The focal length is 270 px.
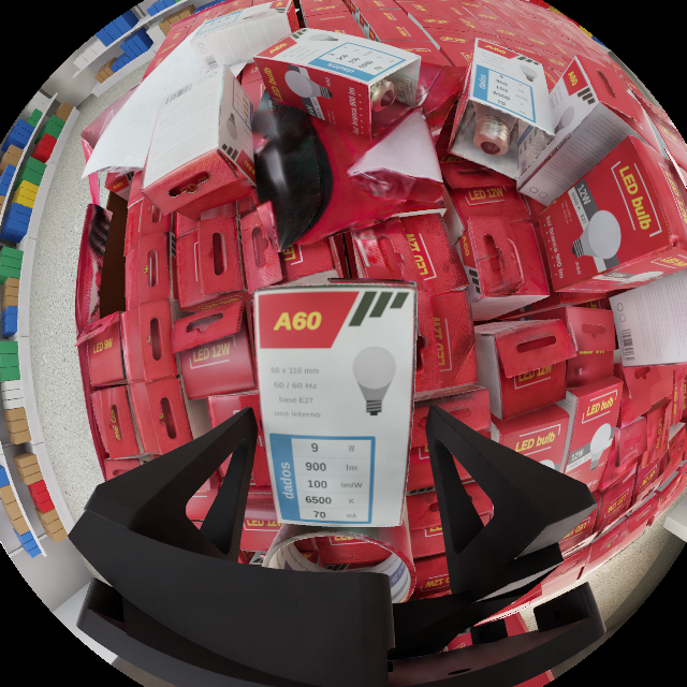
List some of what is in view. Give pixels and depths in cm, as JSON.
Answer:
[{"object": "open box", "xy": [488, 86], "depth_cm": 9.7}, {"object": "red box", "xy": [107, 363], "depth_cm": 17.2}, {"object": "loose box", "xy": [342, 83], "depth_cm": 11.0}]

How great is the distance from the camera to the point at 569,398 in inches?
5.59

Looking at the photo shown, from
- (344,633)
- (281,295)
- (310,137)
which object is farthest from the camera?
(310,137)

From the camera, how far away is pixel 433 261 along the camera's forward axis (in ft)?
0.512

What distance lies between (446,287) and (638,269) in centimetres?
11.9

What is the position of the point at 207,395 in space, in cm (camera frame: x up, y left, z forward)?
(-3.5, 9.1, 16.6)

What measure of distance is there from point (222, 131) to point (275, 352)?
0.135 metres

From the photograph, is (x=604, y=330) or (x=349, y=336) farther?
(x=604, y=330)

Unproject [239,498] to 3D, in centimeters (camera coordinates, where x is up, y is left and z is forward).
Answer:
(-6.0, 4.0, 9.0)

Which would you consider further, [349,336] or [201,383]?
[201,383]

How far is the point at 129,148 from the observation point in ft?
0.559

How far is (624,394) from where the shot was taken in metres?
0.136

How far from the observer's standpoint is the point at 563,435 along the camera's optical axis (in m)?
0.136

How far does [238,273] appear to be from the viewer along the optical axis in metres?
0.164

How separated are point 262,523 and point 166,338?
0.145 m

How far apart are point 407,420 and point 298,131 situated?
198 millimetres

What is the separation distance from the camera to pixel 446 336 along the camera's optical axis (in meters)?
0.154

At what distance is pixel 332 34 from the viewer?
0.108 metres
